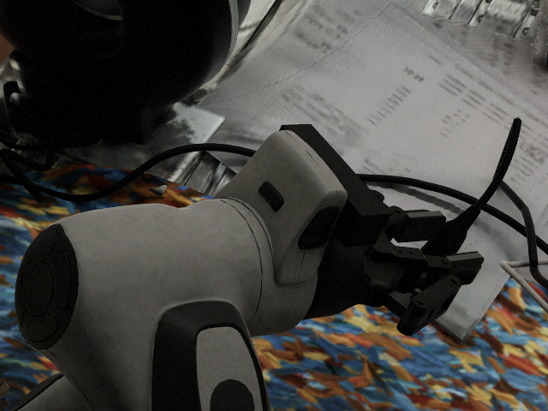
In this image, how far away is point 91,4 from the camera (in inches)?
48.83

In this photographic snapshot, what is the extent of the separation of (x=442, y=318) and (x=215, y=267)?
257mm

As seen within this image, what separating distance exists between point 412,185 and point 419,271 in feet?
0.483

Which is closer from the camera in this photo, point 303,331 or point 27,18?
point 303,331

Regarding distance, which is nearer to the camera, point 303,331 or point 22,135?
point 303,331

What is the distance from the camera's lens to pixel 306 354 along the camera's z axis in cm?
115.4

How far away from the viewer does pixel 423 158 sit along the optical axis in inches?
49.34

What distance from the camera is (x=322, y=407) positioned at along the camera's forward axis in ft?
3.693

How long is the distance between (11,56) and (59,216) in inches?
5.50

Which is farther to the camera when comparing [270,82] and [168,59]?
[270,82]

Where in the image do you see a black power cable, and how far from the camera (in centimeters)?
[491,187], 117.1 centimeters

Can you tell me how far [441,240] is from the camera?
1.174m

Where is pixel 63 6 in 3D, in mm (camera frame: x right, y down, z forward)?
(-162, -153, 1258)

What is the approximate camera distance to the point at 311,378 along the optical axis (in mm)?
1141

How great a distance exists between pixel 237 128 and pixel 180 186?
0.072 m

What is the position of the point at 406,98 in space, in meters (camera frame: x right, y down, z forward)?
(0.104, -0.085, 1.291)

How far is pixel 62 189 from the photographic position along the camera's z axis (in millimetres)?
1265

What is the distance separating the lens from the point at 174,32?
1.159 m
